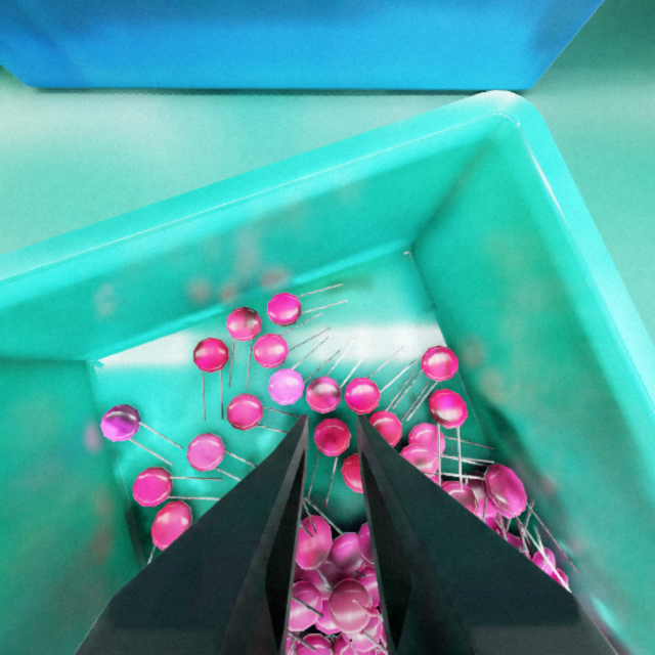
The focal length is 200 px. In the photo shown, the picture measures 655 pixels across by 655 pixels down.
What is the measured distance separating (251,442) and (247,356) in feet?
0.157

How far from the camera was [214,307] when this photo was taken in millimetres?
108

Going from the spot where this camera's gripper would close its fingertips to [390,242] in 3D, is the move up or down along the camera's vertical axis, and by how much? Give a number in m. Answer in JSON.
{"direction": "up", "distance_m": 0.096}

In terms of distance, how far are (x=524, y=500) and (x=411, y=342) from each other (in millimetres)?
89

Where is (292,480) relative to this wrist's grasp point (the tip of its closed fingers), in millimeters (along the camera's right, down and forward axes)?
(-14, -1, -39)

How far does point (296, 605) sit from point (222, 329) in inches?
5.36

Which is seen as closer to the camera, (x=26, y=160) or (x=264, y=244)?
(x=264, y=244)

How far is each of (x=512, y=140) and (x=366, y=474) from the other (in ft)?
0.423

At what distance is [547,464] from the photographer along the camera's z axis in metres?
0.084

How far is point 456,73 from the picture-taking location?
0.389ft

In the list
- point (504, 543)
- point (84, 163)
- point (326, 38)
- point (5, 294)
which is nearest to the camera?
point (504, 543)

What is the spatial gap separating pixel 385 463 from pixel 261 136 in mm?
188

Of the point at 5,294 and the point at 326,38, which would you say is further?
the point at 326,38

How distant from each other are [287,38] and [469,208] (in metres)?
0.135

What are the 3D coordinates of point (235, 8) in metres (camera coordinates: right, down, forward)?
(-0.045, -0.155, 0.096)

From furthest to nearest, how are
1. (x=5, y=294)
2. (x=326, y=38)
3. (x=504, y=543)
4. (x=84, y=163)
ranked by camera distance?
(x=84, y=163)
(x=326, y=38)
(x=5, y=294)
(x=504, y=543)

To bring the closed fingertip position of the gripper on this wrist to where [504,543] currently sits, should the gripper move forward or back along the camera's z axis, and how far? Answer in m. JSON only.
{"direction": "back", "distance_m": 0.066}

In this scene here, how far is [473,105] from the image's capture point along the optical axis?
60 millimetres

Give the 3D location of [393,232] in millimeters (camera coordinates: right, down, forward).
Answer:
(33, -48, 99)

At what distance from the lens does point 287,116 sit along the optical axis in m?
0.129

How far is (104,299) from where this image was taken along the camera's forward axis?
7.6cm

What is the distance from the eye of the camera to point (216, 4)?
9.5 cm

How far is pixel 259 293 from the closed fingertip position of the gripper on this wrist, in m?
0.080

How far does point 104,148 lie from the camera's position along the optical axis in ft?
0.420

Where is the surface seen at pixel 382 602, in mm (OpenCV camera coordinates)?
(17, 86, 62)

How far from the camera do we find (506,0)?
3.66 inches

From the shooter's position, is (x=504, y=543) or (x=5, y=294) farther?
(x=5, y=294)
